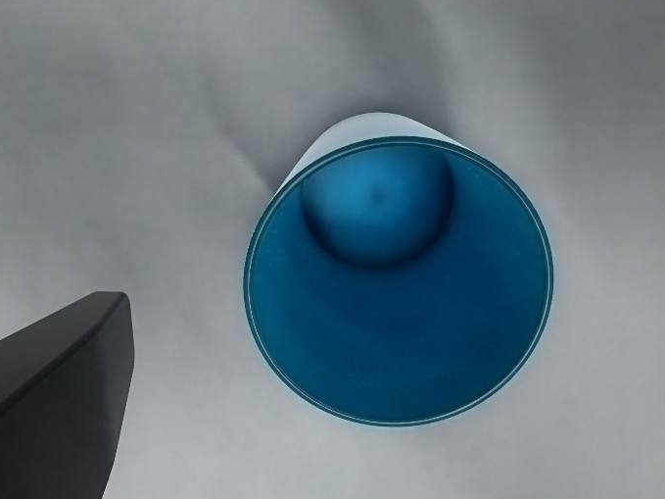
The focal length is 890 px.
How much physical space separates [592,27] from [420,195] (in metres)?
0.042

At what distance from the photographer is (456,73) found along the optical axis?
16.2cm

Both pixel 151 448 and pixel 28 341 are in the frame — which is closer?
pixel 28 341

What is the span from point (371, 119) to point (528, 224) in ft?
0.120

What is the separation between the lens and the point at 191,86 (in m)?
0.163

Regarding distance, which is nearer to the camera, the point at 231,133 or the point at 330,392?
the point at 330,392

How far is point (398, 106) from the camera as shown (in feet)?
0.538

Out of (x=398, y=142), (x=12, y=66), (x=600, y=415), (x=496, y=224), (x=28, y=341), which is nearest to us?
(x=28, y=341)

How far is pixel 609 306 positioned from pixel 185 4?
0.324 feet

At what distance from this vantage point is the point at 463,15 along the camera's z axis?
15.9 centimetres

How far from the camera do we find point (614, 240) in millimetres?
172

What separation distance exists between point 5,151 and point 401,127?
8.3 centimetres

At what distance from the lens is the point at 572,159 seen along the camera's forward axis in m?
0.167

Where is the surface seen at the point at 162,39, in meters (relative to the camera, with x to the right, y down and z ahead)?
(-0.031, -0.038, 0.160)

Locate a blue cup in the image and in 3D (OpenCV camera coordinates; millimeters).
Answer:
(432, 261), at (18, 2, 164)

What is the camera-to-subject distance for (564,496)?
0.190m

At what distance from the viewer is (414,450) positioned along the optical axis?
7.32 inches

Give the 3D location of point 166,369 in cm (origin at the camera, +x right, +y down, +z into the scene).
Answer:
(-3.4, 2.4, 18.0)
